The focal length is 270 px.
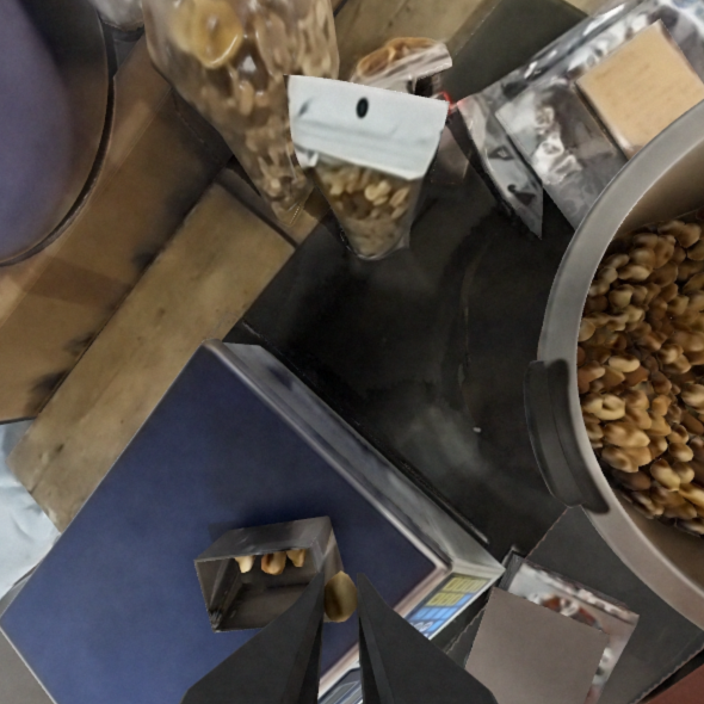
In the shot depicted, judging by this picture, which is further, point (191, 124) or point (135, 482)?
point (191, 124)

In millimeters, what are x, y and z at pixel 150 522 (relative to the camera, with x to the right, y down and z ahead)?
(-155, 131, 191)

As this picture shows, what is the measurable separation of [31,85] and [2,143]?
44 mm

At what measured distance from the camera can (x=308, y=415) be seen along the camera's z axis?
0.212 meters

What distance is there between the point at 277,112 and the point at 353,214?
4.21 inches

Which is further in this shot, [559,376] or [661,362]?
[661,362]

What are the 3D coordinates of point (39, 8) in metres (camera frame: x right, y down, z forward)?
(-0.209, -0.227, 0.180)

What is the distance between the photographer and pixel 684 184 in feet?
0.604

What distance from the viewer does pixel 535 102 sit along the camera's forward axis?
268mm

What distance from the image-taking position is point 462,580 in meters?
0.203

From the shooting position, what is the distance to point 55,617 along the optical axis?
0.664 feet

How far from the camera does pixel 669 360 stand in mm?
199

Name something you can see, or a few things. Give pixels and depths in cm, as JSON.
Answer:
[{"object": "standing nut packet", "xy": [383, 137], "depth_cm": 17.4}, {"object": "metal bowl", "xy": [649, 177], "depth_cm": 14.1}]

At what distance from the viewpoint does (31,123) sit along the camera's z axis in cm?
18.9

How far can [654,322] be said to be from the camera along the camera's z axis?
206 millimetres

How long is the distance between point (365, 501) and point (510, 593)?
210 mm

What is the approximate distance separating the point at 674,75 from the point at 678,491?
33.6cm

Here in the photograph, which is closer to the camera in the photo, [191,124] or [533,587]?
[533,587]
